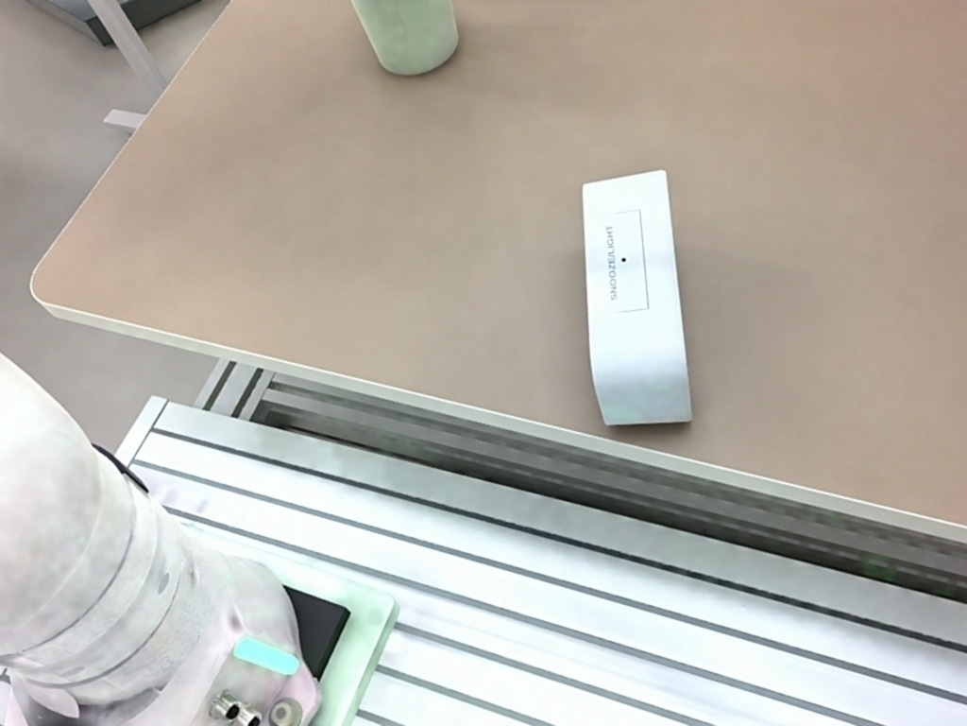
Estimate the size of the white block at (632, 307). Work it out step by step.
True size ≈ 13.8 cm
Edges: (619, 177), (645, 423)
Apparent size = sqrt((645 - 619)^2 + (423 - 177)^2) = 247 px
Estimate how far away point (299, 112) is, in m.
0.72
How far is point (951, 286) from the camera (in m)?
0.52
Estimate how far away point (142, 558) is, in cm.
45.7
